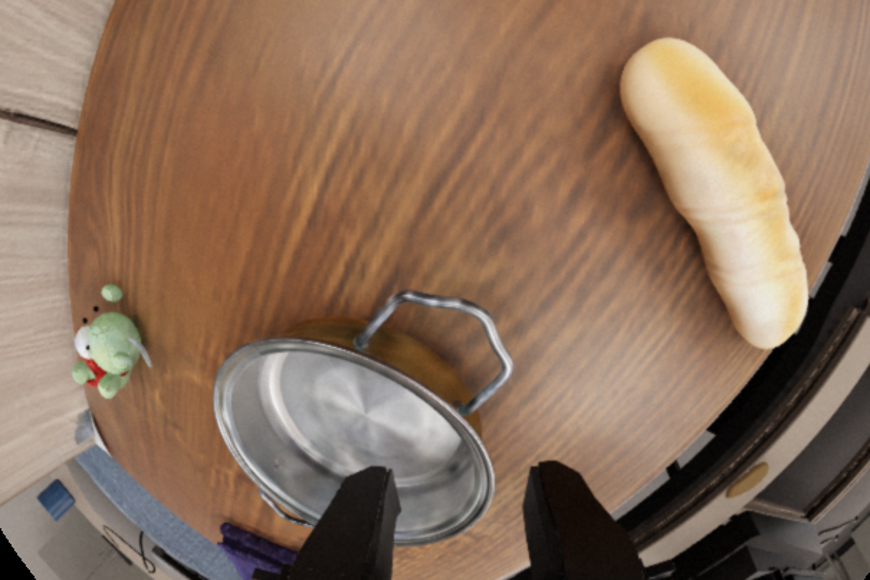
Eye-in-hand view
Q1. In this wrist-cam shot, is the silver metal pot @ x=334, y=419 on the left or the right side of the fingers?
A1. left

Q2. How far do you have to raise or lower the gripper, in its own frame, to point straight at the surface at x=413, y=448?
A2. 1.9 cm down

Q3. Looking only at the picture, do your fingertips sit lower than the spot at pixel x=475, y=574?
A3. no

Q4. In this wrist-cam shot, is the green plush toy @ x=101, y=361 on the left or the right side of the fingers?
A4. left

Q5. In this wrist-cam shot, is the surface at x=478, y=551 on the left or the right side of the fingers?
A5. right

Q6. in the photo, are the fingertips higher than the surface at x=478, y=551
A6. yes

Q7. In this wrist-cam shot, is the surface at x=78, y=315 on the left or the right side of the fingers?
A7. left

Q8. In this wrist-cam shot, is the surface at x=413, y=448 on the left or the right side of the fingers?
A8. left

